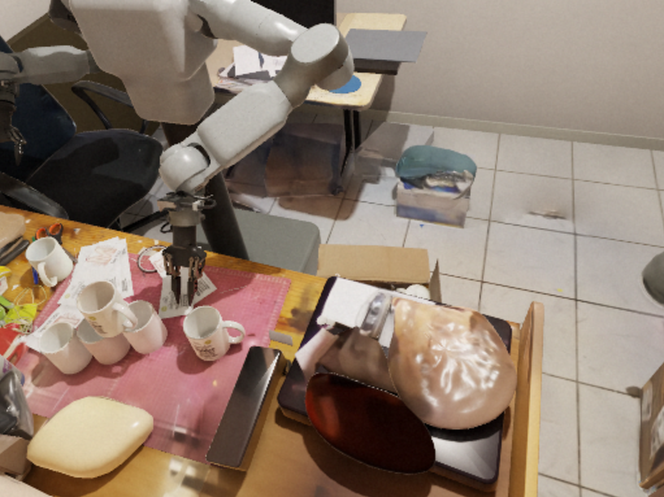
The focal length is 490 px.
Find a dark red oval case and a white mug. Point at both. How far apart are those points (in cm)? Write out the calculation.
Dark red oval case: pixel (385, 439), depth ~ 85.2 cm
White mug: pixel (216, 343), depth ~ 105.2 cm
Gap across the image ~ 34.2 cm
Depth gap = 105.2 - 85.2 = 20.0 cm
Total distance = sqrt(gap across the image**2 + depth gap**2) = sqrt(34.2**2 + 20.0**2) = 39.6 cm
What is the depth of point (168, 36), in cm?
113.8
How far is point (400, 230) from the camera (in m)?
2.288
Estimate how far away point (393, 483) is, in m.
0.878
